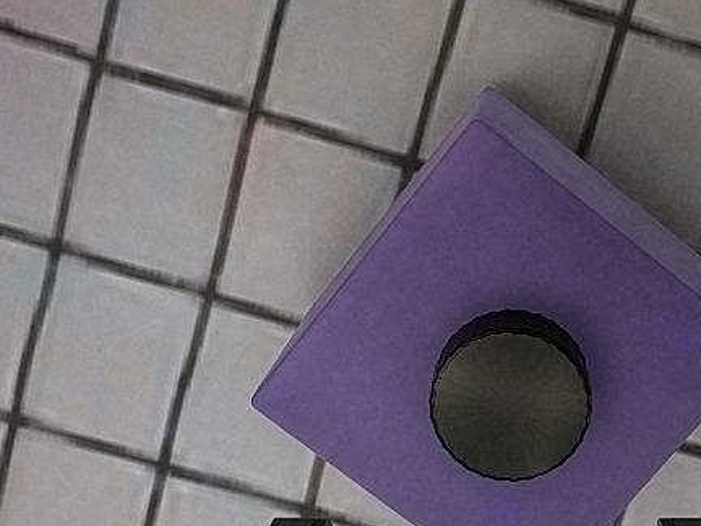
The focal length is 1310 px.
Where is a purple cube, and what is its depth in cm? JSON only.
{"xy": [529, 189], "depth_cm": 24.1}
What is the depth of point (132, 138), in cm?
31.0
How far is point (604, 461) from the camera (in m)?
0.255
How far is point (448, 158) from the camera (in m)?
0.240
